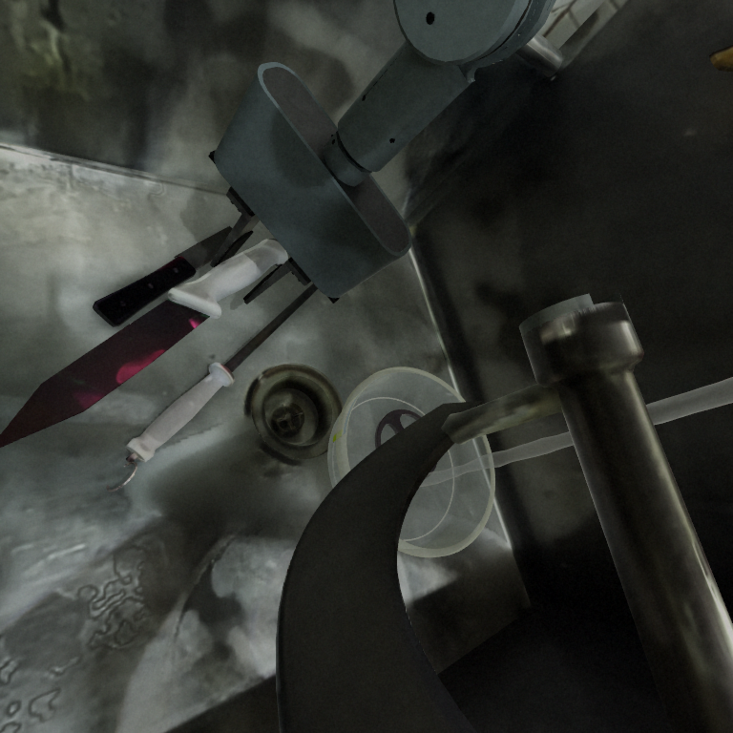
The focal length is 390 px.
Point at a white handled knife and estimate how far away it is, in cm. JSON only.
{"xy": [131, 354], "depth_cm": 31.9}
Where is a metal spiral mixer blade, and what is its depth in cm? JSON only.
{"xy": [330, 627], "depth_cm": 12.1}
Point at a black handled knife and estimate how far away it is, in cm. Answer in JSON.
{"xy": [181, 272], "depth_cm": 43.8}
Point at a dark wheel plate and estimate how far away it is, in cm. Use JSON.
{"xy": [389, 417], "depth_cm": 52.4}
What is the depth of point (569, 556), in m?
0.495
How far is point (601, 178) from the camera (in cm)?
45.4
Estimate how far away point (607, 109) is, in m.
0.447
